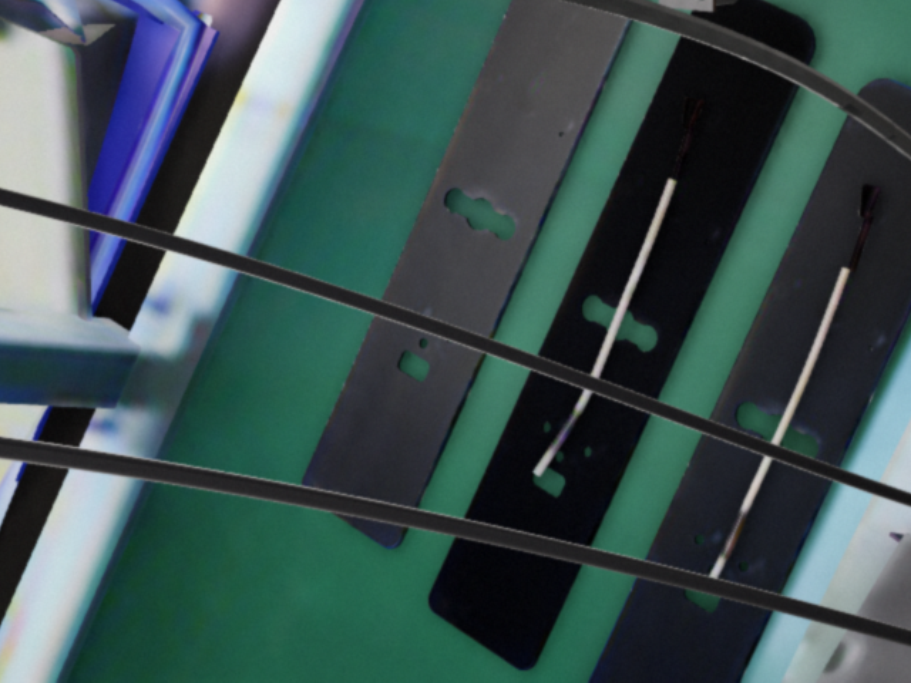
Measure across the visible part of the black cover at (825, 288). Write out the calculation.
Real span ≈ 7.3 cm
Edges: (778, 267), (905, 324)
Apparent span = √((905 − 778)² + (324 − 267)²) = 139 px
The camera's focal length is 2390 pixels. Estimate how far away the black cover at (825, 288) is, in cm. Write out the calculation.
Depth = focal length × real span / apparent span = 2390 × 7.3 / 139 = 125.5 cm
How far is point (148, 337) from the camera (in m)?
1.40
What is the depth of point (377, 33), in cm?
136.0
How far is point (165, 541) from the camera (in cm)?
138.2
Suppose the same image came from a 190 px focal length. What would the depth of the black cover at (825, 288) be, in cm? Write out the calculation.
Depth = focal length × real span / apparent span = 190 × 7.3 / 139 = 10.0 cm
